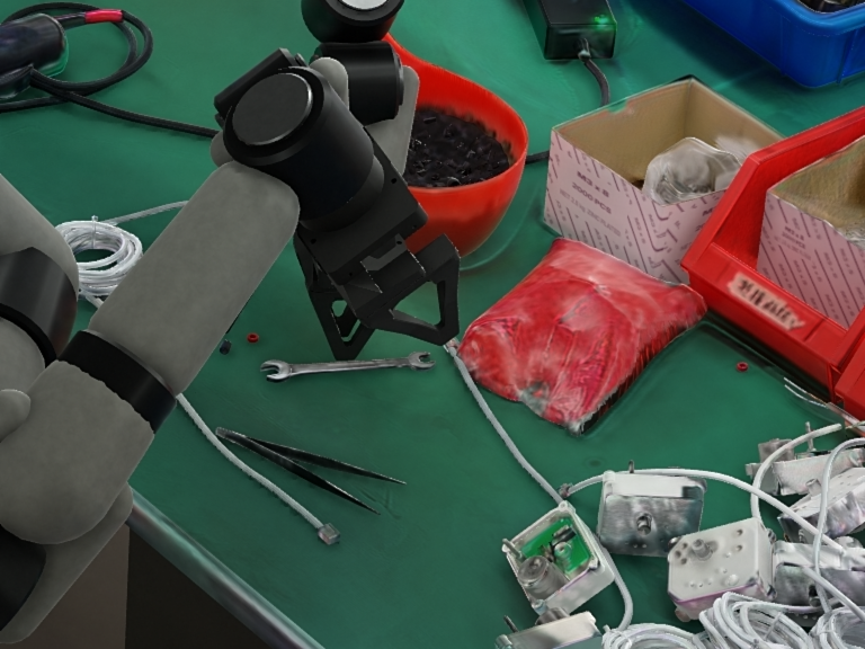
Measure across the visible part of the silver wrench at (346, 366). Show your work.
Real size: about 11.3 cm
Edges: (278, 371), (435, 361)
Size in pixels = sqrt((435 - 278)^2 + (371 - 361)^2) = 157 px
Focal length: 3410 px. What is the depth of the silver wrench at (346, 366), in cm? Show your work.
Depth = focal length * real size / size in pixels = 3410 * 11.3 / 157 = 245.4 cm
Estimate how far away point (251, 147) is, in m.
1.769
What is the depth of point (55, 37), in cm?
266.1
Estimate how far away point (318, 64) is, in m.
1.844
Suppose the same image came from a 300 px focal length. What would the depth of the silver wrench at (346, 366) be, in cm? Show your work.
Depth = focal length * real size / size in pixels = 300 * 11.3 / 157 = 21.6 cm
